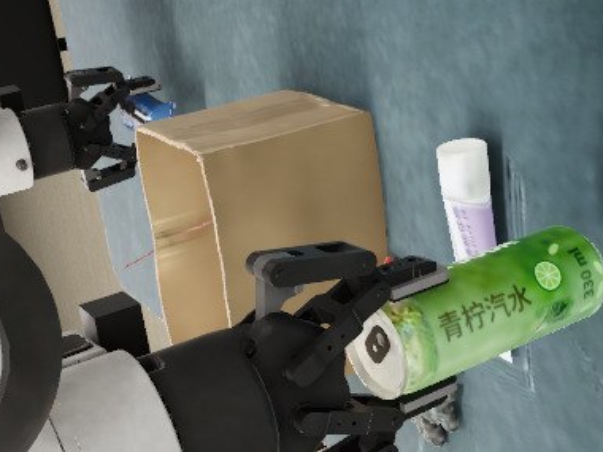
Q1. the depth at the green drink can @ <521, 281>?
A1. That's 49.1 centimetres.

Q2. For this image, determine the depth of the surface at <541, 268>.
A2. That's 49.9 centimetres.

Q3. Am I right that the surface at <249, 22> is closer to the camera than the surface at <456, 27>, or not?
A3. Nope.

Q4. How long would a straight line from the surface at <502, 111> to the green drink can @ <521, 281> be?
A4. approx 16.9 centimetres

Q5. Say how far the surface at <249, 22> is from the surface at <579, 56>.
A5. About 40.9 centimetres.

